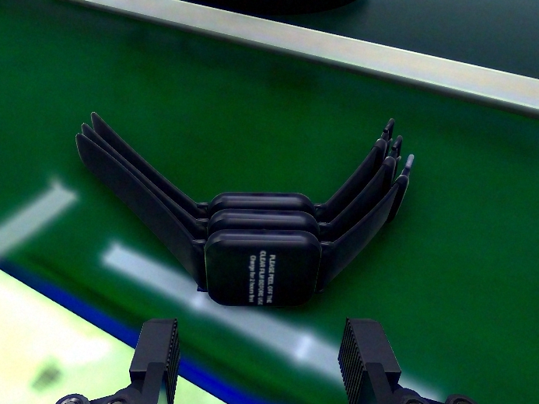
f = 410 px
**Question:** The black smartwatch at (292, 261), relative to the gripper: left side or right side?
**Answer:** right

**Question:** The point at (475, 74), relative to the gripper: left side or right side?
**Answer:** right

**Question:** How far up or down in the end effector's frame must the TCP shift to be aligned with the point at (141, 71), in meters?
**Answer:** up by 0.022

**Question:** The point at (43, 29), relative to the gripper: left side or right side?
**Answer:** left

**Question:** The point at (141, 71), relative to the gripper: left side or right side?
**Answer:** left

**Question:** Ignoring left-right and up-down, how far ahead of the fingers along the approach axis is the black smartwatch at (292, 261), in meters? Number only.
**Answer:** 0.035

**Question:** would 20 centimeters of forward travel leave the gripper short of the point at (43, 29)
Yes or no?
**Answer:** Yes.

